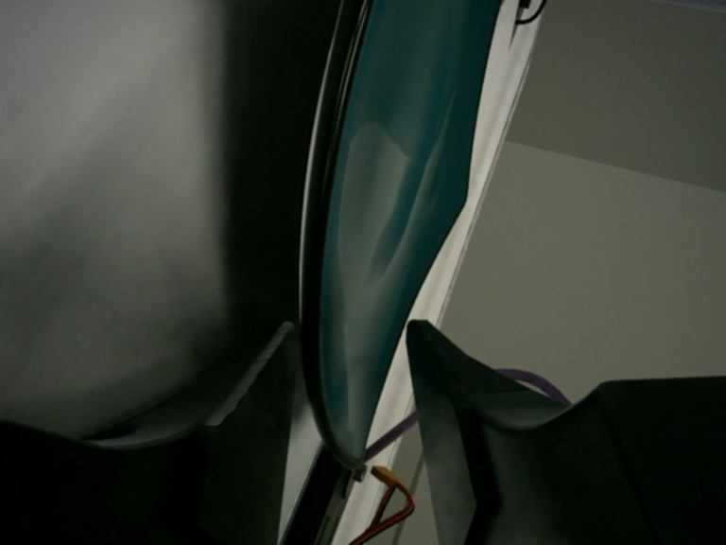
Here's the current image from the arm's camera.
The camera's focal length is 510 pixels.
Is the dark square plate at x=412, y=173 in front of pixel x=493, y=491, as seen from the camera?
a: Yes
b: No
-> b
What depth would a depth sensor at the camera report for pixel x=457, y=472?
a: 3.4 inches
b: 6.9 inches
c: 1.7 inches
-> a
Work out which of pixel x=440, y=130 and pixel x=444, y=428 is closer to the camera.
a: pixel x=440, y=130
b: pixel x=444, y=428
-> b
is pixel x=617, y=534 more distant from the lens than pixel x=373, y=117
a: No
b: Yes
-> a
